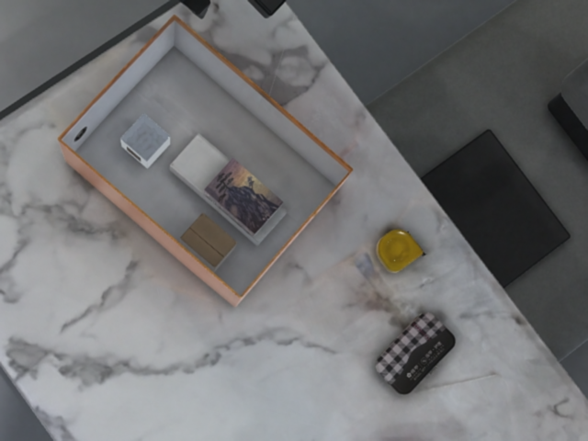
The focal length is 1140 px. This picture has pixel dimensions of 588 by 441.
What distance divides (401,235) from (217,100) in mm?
290

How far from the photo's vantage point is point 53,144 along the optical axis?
1419 millimetres

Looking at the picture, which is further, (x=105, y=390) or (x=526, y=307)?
(x=526, y=307)

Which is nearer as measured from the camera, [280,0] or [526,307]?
[280,0]

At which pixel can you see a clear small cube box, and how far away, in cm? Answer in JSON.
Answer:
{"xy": [150, 140], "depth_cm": 138.5}

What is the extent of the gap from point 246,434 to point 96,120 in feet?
1.396

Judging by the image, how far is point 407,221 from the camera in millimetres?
1451

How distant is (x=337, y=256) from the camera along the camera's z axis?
4.704ft

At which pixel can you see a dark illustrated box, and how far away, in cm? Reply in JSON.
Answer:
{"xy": [250, 193], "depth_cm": 138.3}

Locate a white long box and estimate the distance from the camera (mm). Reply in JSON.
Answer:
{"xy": [197, 175], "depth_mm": 1401}

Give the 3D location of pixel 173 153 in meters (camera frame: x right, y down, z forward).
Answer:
(-0.152, -0.084, 1.428)

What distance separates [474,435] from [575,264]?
368mm

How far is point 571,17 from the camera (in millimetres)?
1722

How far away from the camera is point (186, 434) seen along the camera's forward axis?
137.7 centimetres

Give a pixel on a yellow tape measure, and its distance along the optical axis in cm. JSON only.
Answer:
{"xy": [393, 243], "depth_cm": 142.4}

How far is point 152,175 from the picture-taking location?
1420mm

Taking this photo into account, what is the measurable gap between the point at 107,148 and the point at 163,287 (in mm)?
188

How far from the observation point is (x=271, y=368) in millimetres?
1401

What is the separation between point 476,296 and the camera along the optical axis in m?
1.444

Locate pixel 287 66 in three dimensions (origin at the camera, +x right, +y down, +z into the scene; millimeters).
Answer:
(-9, -199, 1469)

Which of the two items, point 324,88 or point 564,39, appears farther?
point 564,39
